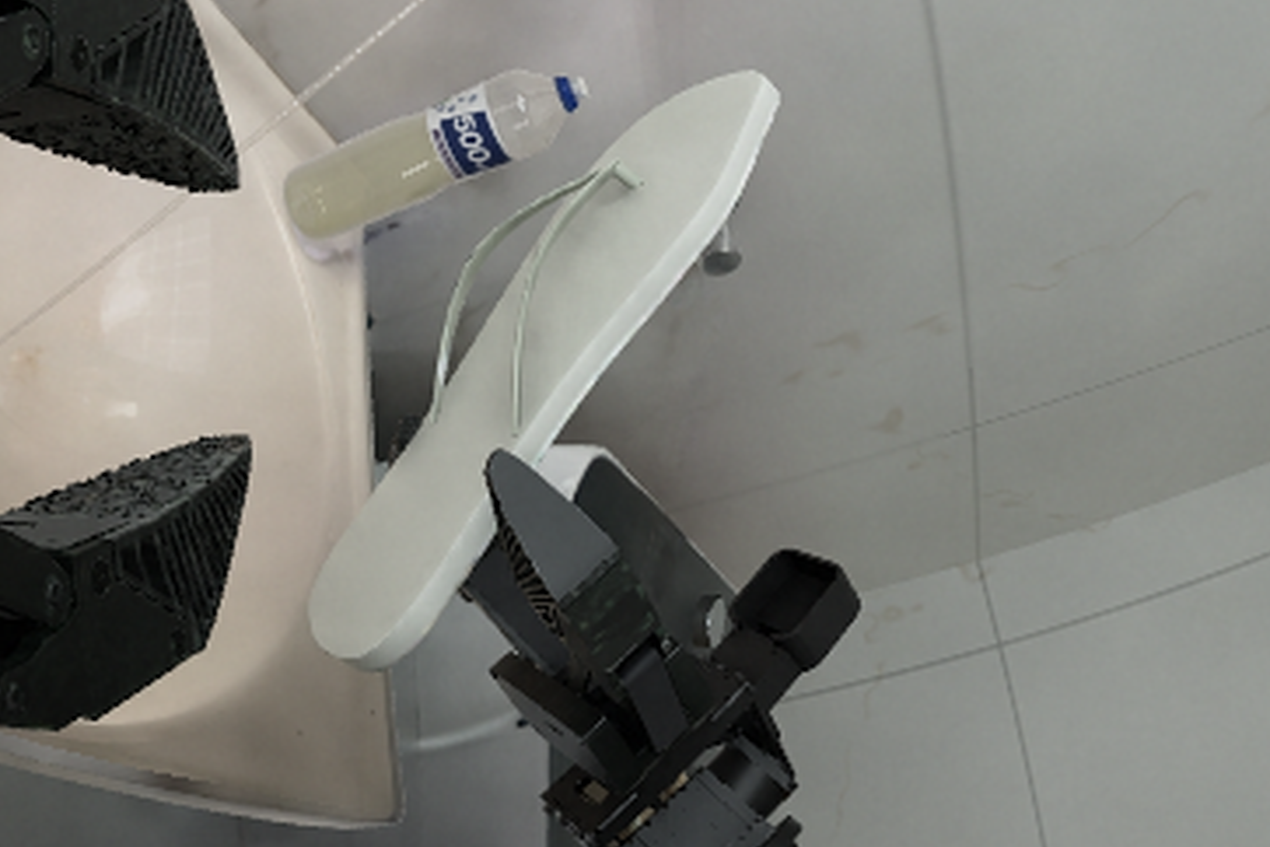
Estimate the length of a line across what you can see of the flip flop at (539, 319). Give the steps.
Real size: about 26.6 cm
Endpoints: (313, 633), (714, 77)
Size in the image = sqrt((714 - 313)^2 + (633 - 77)^2) = 686 px
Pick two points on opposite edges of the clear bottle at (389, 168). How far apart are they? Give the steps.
Real size: about 20.5 cm
Endpoints: (287, 212), (559, 96)
Size in the image = sqrt((559 - 287)^2 + (212 - 96)^2) = 296 px
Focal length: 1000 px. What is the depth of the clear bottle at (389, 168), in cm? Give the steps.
Depth = focal length * real size / size in the image = 1000 * 20.5 / 296 = 69.3 cm
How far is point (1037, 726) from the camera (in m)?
1.586
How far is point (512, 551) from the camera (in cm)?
31.5
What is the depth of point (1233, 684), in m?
1.452
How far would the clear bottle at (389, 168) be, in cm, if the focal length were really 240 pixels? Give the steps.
Depth = focal length * real size / size in the image = 240 * 20.5 / 296 = 16.6 cm
